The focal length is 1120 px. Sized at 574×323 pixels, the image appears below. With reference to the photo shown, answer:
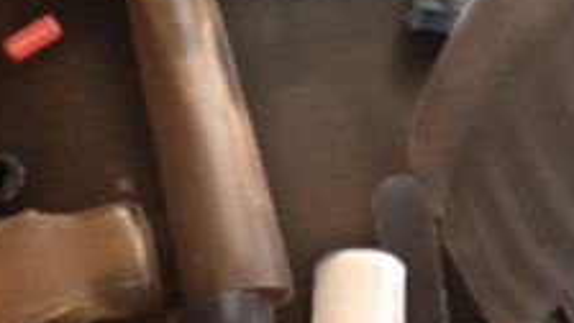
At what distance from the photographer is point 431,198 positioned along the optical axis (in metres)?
0.23

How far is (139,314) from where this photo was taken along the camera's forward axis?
313 millimetres

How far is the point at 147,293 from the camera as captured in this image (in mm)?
293

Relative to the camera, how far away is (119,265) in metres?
0.29

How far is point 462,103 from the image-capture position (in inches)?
7.70

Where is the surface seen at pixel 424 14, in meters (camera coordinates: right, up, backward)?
(0.043, 0.046, -0.349)

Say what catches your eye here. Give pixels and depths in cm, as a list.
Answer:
- hammer [67, 283]: 29.0 cm
- small red cylinder [16, 42]: 34.0 cm
- white cylinder [362, 285]: 29.0 cm

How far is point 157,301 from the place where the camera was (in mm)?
302

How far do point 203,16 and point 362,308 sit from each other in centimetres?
9.7

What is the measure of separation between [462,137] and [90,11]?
183 millimetres

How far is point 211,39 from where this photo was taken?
32.1cm

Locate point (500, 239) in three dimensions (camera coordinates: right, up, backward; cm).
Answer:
(3.7, -1.4, -19.4)

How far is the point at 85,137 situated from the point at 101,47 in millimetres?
31

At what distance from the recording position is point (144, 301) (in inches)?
11.60
